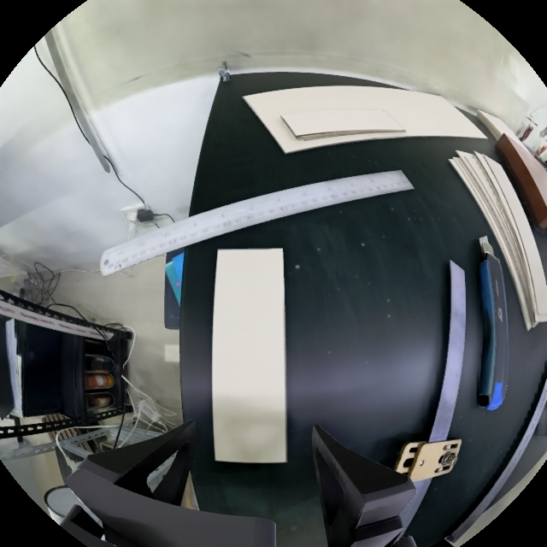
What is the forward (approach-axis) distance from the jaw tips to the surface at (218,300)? Roughly 5.3 centimeters.
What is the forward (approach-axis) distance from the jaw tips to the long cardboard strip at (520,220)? Roughly 7.0 centimeters.
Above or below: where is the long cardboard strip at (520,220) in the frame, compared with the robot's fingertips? The long cardboard strip at (520,220) appears above the robot's fingertips in the frame.
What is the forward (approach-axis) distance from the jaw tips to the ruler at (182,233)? Roughly 7.9 centimeters.
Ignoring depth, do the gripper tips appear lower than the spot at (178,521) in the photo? No.
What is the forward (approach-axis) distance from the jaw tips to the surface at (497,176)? Roughly 10.3 centimeters.
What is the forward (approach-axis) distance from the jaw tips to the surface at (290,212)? Roughly 8.6 centimeters.
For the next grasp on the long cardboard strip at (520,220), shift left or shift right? The answer is right.
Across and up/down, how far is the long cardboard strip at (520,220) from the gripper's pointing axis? It's 34.6 centimeters to the right and 16.2 centimeters up in the gripper's frame.
